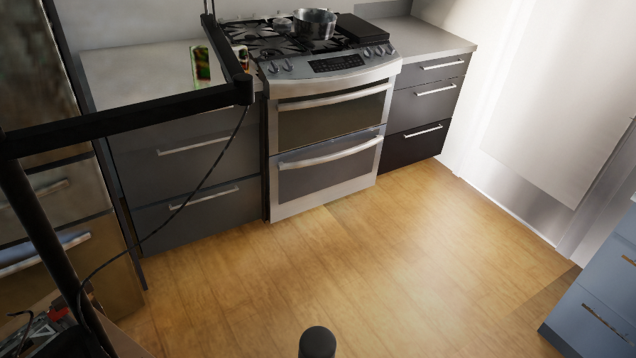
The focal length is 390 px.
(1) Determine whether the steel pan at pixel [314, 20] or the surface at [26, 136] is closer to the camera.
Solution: surface at [26, 136]
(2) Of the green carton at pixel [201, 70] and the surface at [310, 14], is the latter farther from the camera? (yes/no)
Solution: yes
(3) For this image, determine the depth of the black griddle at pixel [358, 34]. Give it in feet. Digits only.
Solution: 6.5
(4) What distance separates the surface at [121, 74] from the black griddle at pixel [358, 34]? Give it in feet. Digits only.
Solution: 3.7
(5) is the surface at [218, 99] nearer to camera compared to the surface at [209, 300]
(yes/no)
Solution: yes
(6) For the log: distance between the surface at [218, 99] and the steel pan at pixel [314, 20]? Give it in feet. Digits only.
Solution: 5.4
